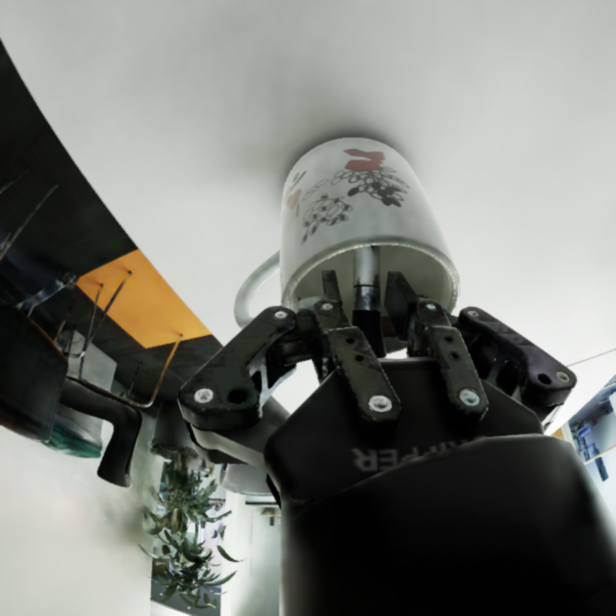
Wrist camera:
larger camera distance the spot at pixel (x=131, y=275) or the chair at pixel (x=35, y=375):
the spot at pixel (x=131, y=275)
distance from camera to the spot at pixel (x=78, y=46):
11.3 centimeters
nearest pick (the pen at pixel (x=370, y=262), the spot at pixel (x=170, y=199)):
the pen at pixel (x=370, y=262)
